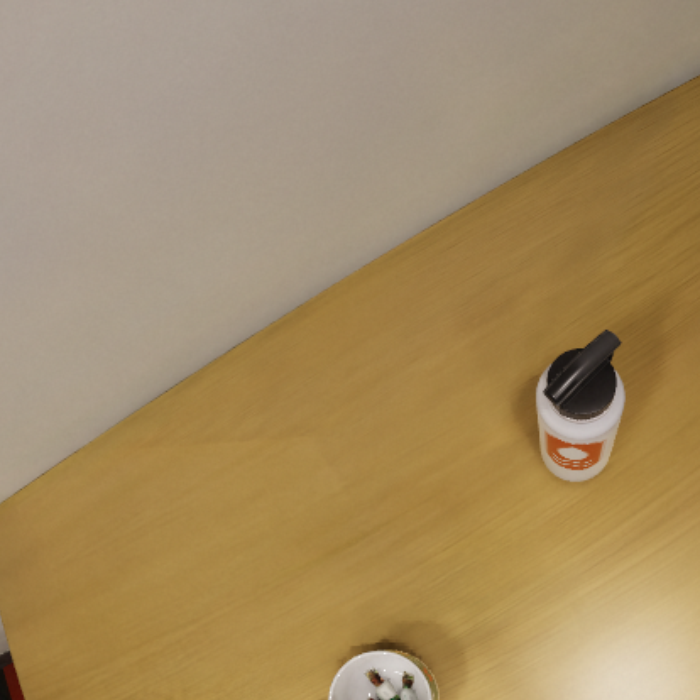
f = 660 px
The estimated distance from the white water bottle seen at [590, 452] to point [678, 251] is 39.0cm.
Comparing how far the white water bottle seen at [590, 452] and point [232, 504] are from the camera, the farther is point [232, 504].
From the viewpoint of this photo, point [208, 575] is 87.1cm away.
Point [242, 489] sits 91.0cm from the camera.
